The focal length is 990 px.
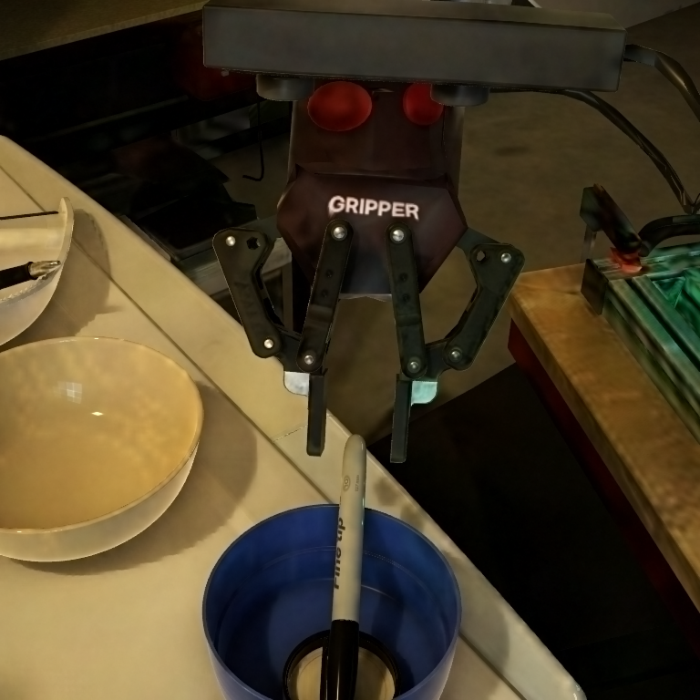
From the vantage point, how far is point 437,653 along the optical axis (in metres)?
0.444

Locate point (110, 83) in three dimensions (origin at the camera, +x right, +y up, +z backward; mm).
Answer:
(-326, 363, -1354)

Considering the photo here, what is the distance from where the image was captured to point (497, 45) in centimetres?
33.5

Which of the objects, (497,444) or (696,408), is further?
(497,444)

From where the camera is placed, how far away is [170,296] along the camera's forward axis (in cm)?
65.9

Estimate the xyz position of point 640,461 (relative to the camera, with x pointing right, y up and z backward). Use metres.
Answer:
(0.233, -0.090, -0.799)

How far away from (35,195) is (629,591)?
1.343 m

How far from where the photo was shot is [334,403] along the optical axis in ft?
6.985

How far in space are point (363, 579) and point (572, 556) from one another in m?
1.416

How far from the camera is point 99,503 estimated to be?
50.9cm

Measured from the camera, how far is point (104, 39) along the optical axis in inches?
54.25

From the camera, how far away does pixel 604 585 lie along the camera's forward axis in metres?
1.756

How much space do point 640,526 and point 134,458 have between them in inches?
17.86

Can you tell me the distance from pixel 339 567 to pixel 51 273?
0.279m

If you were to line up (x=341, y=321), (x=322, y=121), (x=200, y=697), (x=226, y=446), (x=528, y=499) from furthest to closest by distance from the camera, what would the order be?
(x=341, y=321), (x=528, y=499), (x=226, y=446), (x=200, y=697), (x=322, y=121)

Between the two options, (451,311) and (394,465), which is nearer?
(394,465)

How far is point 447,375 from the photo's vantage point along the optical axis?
2.209 metres
